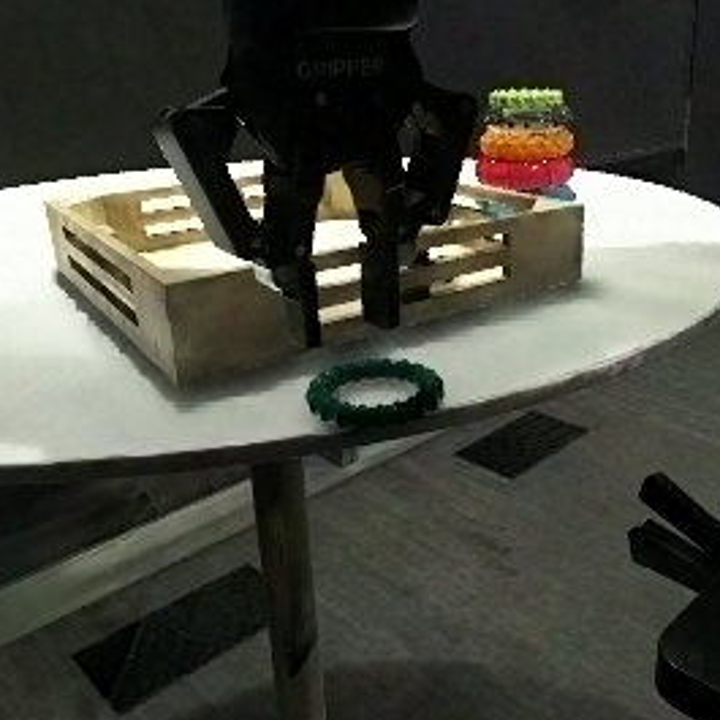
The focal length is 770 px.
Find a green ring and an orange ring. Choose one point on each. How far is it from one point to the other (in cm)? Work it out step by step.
Green ring: pixel (427, 392), depth ≈ 34.4 cm
Orange ring: pixel (498, 145), depth ≈ 70.7 cm
Offset across the image ≈ 20.6 cm
Depth offset = 70.7 - 34.4 = 36.3 cm
Straight-line distance = √(offset across the image² + depth offset²) = √(20.6² + 36.3²) = 41.7 cm
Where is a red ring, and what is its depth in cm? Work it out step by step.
Location: (506, 175)
Edges: (476, 172), (573, 172)
Size in the image = 573 - 476 = 97 px
True size ≈ 9.0 cm
Depth = focal length · true size / size in the image = 770 · 9.0 / 97 = 71.4 cm
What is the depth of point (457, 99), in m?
0.332
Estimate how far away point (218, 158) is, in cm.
27.7
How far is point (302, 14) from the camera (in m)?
0.266
